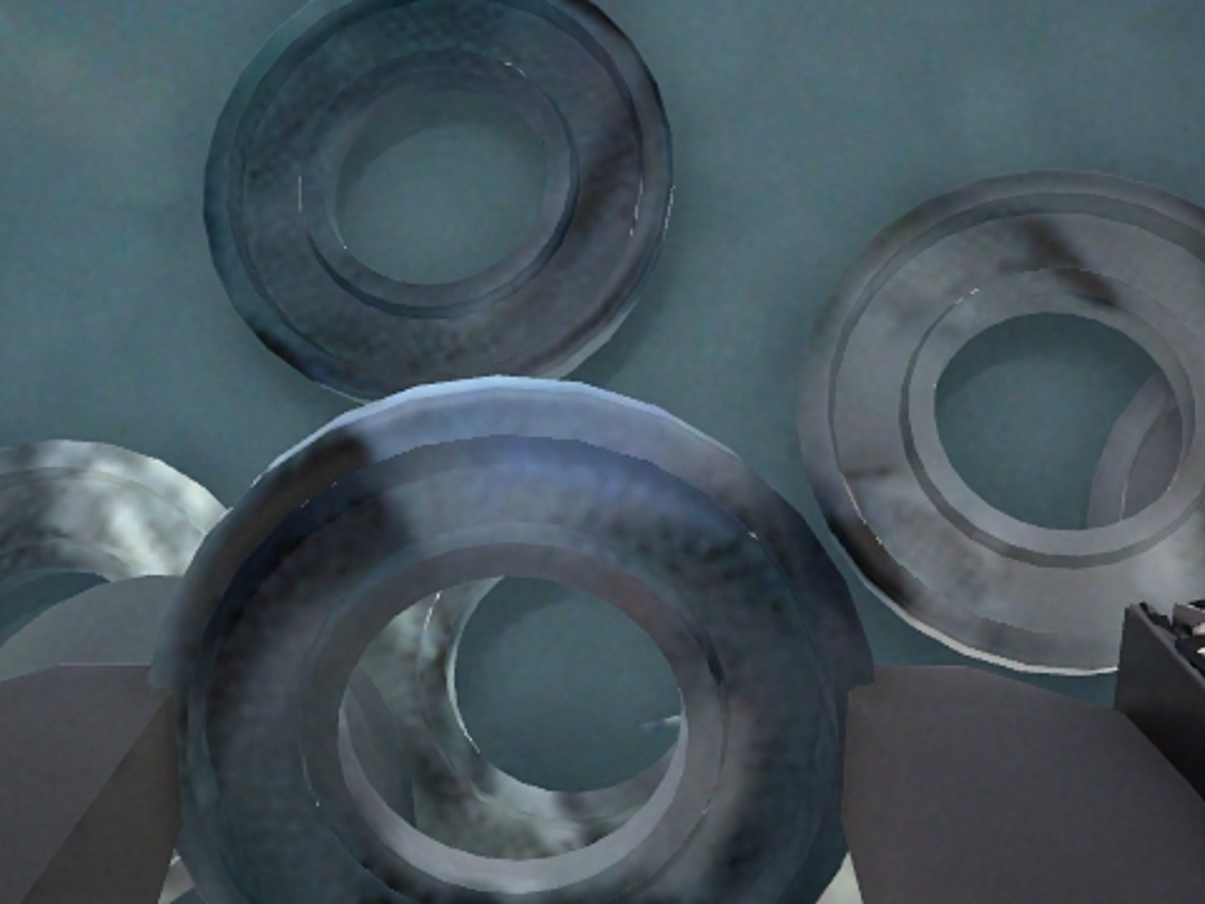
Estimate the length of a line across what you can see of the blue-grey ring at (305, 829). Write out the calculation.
Real size ≈ 4.5 cm
Edge pixels: (158, 639), (866, 639)
Apparent size = 866 - 158 = 708 px
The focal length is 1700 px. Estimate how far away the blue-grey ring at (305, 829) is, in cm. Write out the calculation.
Distance from the camera = focal length · real size / apparent size = 1700 · 4.5 / 708 = 10.8 cm
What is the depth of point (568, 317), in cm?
16.7
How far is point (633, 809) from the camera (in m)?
0.148
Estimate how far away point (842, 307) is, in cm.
15.9
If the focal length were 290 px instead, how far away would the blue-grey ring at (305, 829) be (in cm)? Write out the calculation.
Distance from the camera = focal length · real size / apparent size = 290 · 4.5 / 708 = 1.8 cm
